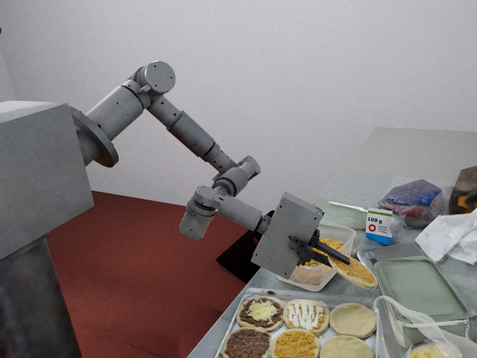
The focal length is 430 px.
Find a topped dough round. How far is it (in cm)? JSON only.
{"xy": [359, 275], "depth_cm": 81.9}
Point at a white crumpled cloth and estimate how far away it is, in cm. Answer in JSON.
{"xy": [466, 243], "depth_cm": 113.6}
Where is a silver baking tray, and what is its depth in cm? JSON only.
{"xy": [233, 326], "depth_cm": 95.3}
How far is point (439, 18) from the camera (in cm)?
226.7
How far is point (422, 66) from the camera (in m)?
2.391
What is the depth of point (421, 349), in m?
0.771
